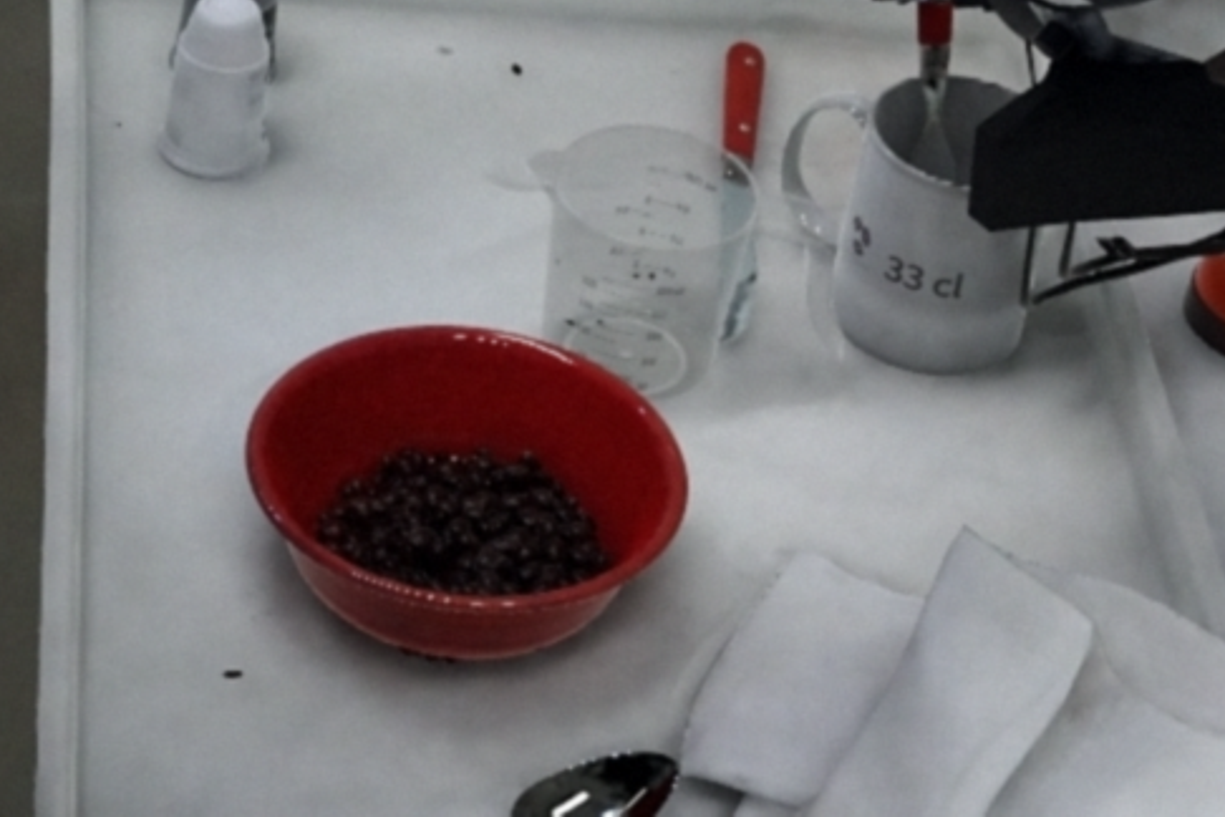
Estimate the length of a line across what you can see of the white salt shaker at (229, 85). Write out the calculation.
Real size ≈ 3.9 cm
Edge pixels: (172, 85), (267, 85)
Size in pixels = 267 − 172 = 95 px
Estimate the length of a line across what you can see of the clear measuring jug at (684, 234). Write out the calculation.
Real size ≈ 10.1 cm
Edge pixels: (672, 128), (701, 380)
Size in pixels = √((701 − 672)² + (380 − 128)²) = 254 px
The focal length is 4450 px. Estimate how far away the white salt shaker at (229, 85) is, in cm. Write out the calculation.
Distance from the camera = focal length × real size / size in pixels = 4450 × 3.9 / 95 = 182.7 cm
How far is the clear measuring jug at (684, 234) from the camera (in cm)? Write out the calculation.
Distance from the camera = focal length × real size / size in pixels = 4450 × 10.1 / 254 = 176.9 cm
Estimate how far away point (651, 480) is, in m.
1.659
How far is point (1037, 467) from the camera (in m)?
1.773
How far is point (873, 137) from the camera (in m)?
1.779
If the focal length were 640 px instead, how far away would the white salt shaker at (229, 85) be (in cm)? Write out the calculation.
Distance from the camera = focal length × real size / size in pixels = 640 × 3.9 / 95 = 26.3 cm
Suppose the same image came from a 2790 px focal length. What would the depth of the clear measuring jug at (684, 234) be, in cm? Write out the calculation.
Distance from the camera = focal length × real size / size in pixels = 2790 × 10.1 / 254 = 110.9 cm
